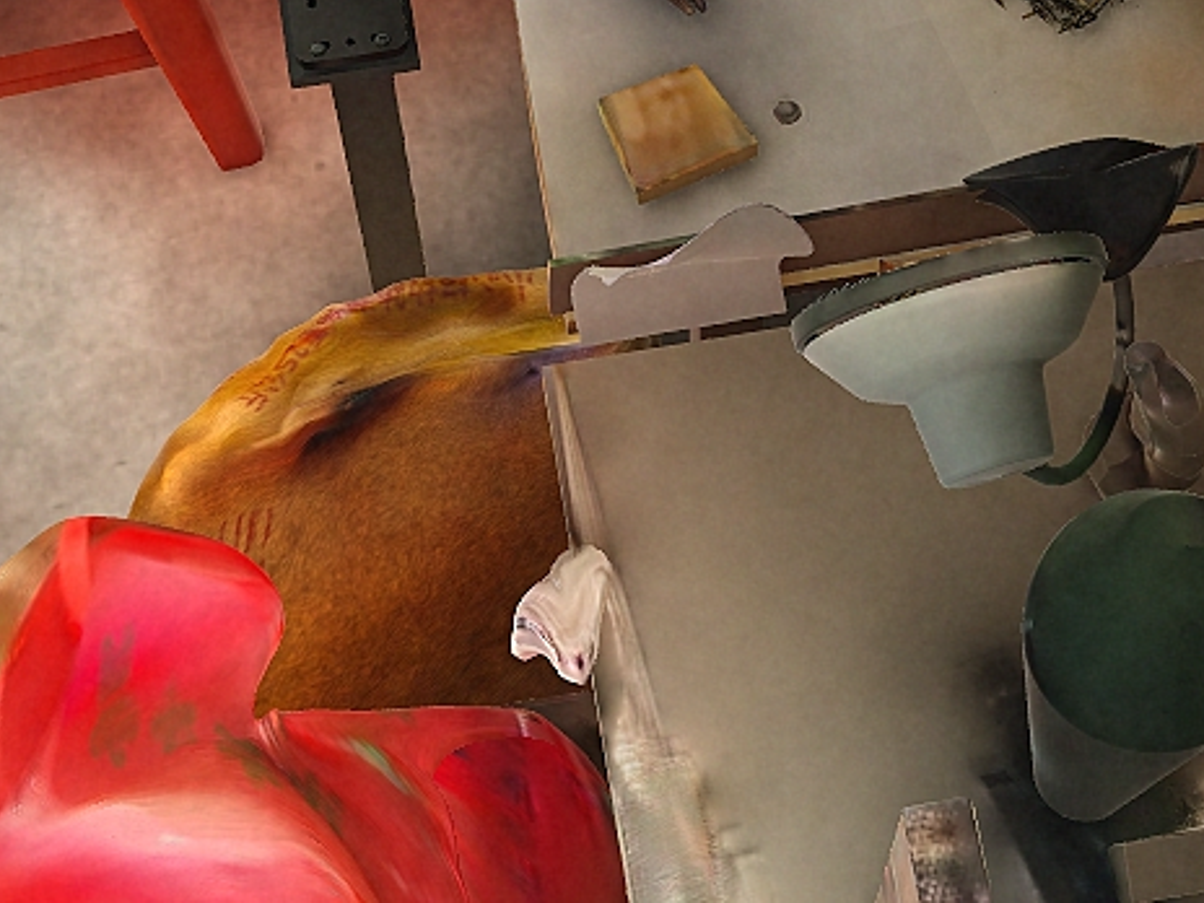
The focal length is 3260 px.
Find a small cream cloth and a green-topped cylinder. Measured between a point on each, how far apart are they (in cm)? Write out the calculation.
Small cream cloth: at (582, 579), depth ≈ 185.4 cm
Green-topped cylinder: at (1130, 613), depth ≈ 166.9 cm
Difference in the image plane ≈ 30.1 cm
Depth difference = 185.4 - 166.9 = 18.5 cm
Straight-line distance = √(difference in the image plane² + depth difference²) = √(30.1² + 18.5²) = 35.3 cm
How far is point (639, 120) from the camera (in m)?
1.98
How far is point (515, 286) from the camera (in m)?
2.15
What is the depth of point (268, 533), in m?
2.17
